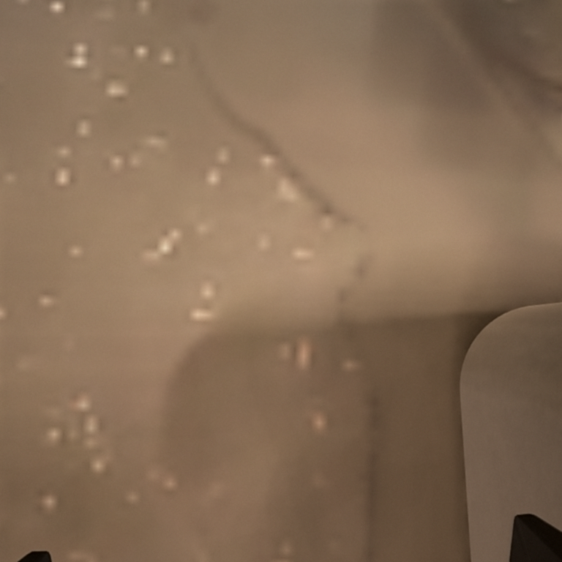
How far is the surface at <552, 353> from the surface at <555, 525>, in centimeters? -> About 6.9 cm.
Find the depth of the surface at <489, 361>. (Unit: centimeters) -> About 35.7 cm.
What's the distance from my viewpoint to the surface at <555, 525>, in centimeters? -> About 26.7 cm.
Determine the distance from the surface at <484, 420> to the surface at <545, 476>. (Unit: centimeters) -> About 8.1 cm.
Can you tell me whether the surface at <499, 551> or the surface at <465, 421> is closer to the camera? -> The surface at <499, 551>.
